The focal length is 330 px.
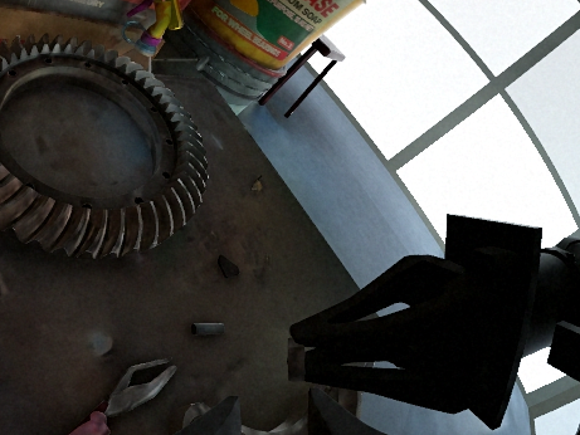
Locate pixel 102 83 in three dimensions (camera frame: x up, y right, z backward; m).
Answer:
(0.153, -0.214, -0.318)

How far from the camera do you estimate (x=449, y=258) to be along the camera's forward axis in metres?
0.170

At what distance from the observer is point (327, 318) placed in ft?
0.434

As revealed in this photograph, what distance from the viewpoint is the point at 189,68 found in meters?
0.633

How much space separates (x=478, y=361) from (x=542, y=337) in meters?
0.049

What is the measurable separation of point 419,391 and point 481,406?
55 millimetres

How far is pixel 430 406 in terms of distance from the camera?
11.5 centimetres

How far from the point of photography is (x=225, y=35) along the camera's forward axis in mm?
585

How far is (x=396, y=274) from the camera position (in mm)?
153

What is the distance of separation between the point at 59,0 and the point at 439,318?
0.627 m

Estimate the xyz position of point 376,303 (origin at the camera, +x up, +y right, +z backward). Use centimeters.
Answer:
(-4.0, 4.0, -14.7)

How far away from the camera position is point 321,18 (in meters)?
0.587

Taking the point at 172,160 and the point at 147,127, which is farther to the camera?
the point at 147,127

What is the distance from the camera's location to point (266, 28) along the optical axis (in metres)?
0.576

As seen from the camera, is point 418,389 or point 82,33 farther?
point 82,33

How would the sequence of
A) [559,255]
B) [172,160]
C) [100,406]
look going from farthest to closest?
[172,160]
[100,406]
[559,255]

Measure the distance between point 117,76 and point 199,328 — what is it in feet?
0.969
